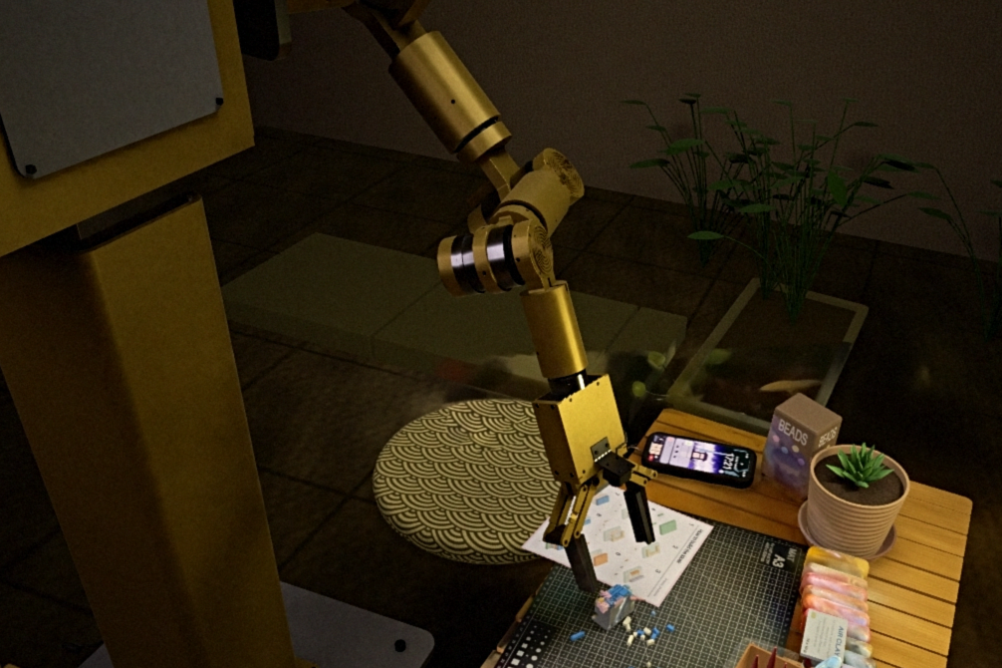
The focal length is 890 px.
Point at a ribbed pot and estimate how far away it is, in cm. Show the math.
Location: (866, 477)
Edge pixels: (808, 485), (899, 510)
Apparent size = √((899 - 808)² + (510 - 485)²) = 94 px
Physical size ≈ 11.5 cm
Depth = focal length × physical size / apparent size = 890 × 11.5 / 94 = 108.9 cm
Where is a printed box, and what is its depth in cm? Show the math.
Location: (790, 442)
Edge pixels: (775, 481), (817, 403)
Apparent size = √((817 - 775)² + (481 - 403)²) = 89 px
Physical size ≈ 13.0 cm
Depth = focal length × physical size / apparent size = 890 × 13.0 / 89 = 130.0 cm
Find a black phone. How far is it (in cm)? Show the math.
Location: (676, 456)
Edge pixels: (629, 446), (754, 470)
Apparent size = √((754 - 629)² + (470 - 446)²) = 127 px
Physical size ≈ 19.0 cm
Depth = focal length × physical size / apparent size = 890 × 19.0 / 127 = 133.1 cm
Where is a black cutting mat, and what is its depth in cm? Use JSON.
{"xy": [737, 584], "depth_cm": 112.5}
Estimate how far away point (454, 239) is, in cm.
90.8
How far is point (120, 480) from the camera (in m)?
0.899
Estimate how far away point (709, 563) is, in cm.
115.3
